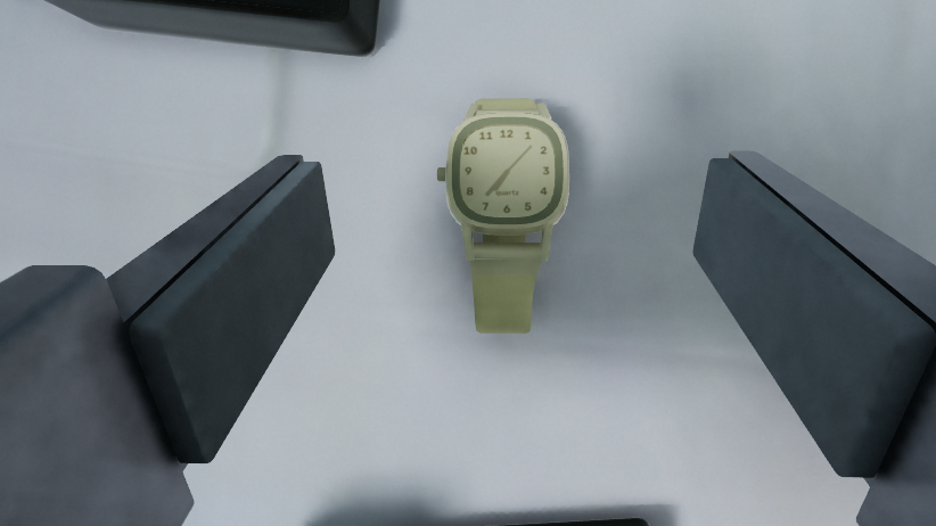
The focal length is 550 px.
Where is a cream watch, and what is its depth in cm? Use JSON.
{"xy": [492, 162], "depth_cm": 15.0}
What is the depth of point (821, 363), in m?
0.06
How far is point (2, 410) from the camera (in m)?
0.04
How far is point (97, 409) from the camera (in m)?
0.04
